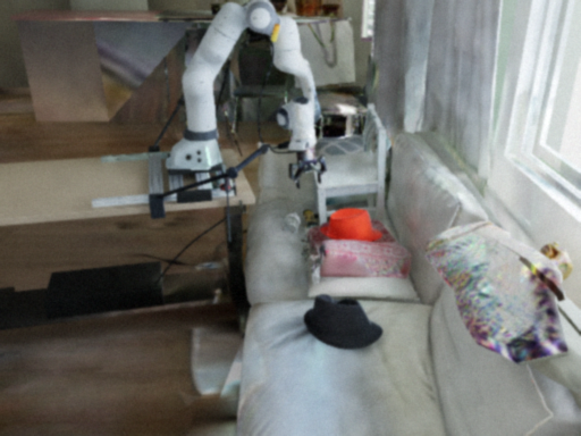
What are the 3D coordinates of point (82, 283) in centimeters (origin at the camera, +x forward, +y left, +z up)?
(245.9, 90.4, -28.3)

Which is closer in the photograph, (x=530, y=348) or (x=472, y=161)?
(x=530, y=348)

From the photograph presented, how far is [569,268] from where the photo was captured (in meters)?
1.53

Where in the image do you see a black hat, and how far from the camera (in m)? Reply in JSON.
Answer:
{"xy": [335, 323], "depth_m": 1.838}

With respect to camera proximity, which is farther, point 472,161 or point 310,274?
point 472,161

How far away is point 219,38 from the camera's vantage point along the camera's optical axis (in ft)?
6.65

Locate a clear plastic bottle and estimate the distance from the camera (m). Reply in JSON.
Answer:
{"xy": [293, 223], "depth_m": 2.492}

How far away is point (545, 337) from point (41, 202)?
5.505ft

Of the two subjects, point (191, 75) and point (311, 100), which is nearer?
point (191, 75)

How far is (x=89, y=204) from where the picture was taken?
78.88 inches

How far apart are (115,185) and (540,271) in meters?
1.53

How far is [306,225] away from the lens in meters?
2.57

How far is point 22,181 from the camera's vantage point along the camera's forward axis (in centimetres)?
220.6

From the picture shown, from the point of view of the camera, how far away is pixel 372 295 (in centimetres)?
208.6

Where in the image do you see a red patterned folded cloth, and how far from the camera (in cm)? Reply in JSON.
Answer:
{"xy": [390, 263], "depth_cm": 211.7}

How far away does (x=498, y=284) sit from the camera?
138.9 centimetres

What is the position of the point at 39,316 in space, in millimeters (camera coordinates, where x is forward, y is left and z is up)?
(2390, 1061, -414)

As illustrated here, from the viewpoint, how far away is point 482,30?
2.16 meters

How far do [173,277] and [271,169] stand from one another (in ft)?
2.38

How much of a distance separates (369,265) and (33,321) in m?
1.41
